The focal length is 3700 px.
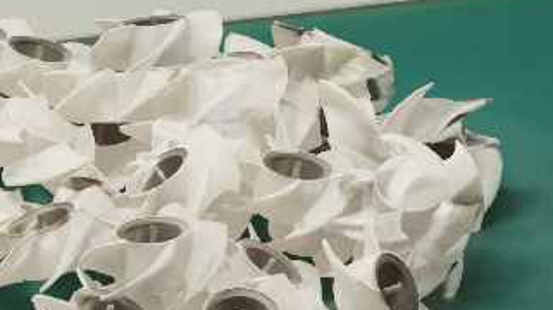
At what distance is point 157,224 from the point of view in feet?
3.715

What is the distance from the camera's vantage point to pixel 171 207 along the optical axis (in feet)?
3.741

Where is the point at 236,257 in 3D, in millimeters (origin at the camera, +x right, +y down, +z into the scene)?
(-12, 32, 1146)

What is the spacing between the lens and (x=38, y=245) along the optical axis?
3.736 feet

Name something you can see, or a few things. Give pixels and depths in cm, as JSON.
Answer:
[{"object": "rotor", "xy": [186, 254], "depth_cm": 111.9}]

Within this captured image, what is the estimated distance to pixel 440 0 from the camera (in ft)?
4.388

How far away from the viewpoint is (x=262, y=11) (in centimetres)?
133.0

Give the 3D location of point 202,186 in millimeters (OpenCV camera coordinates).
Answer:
(-23, 10, 1141)

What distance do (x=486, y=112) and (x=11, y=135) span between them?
0.184 m

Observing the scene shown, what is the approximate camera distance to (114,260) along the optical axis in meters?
1.122

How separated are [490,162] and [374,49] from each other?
10.9cm

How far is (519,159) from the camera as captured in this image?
124.5 centimetres

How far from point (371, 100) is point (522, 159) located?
0.061 metres

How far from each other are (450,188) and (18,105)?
5.71 inches

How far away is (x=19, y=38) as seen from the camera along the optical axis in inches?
49.44
